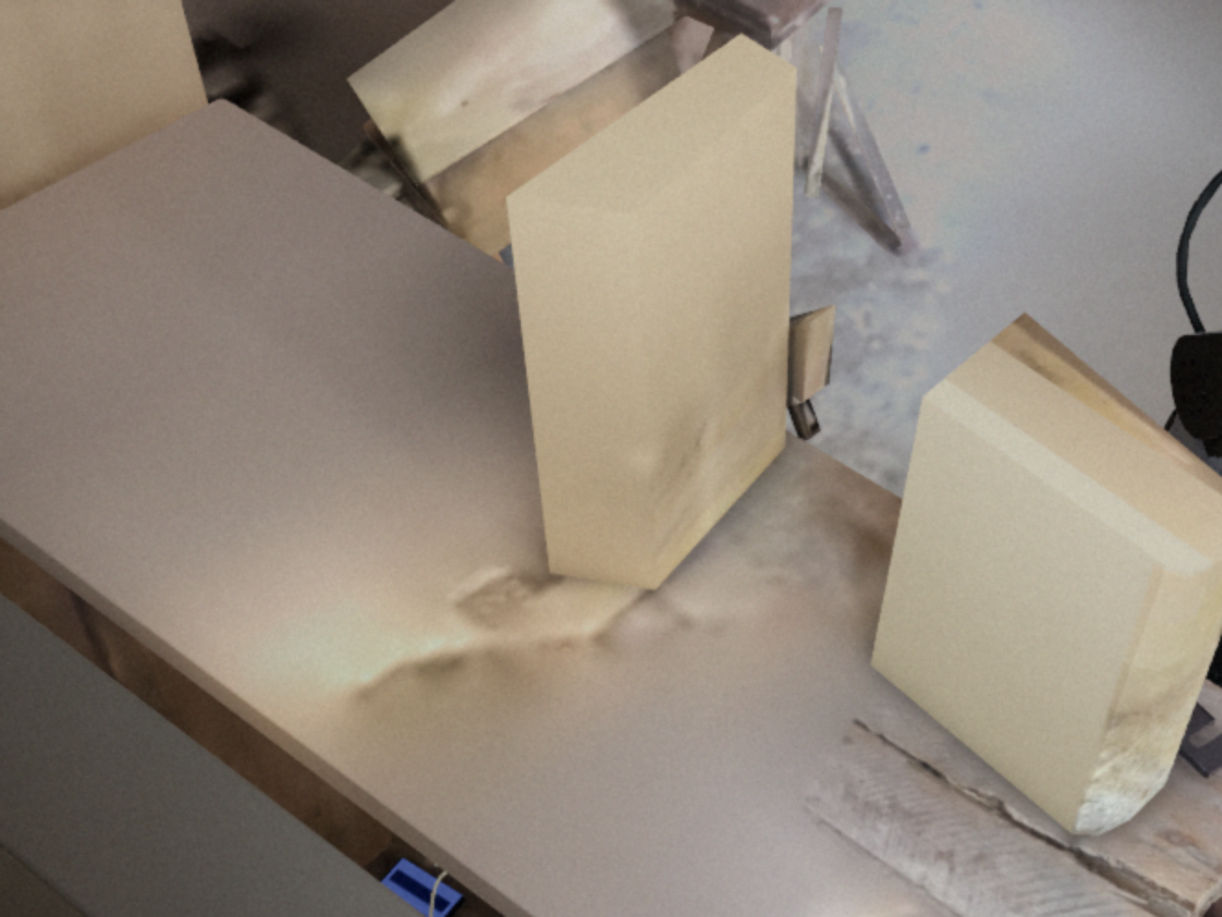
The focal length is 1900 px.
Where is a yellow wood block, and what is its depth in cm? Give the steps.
Pixel: (1027, 606)
Opposite edges: (911, 457), (1197, 698)
Size in the image = √((1197 - 911)² + (698 - 457)²) = 374 px
Actual size ≈ 16.9 cm
Distance = focal length × actual size / size in the image = 1900 × 16.9 / 374 = 85.9 cm
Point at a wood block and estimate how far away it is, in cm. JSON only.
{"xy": [663, 348], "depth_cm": 89.8}
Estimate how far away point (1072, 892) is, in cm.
89.7
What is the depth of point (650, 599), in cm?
101.4
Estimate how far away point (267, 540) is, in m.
1.044
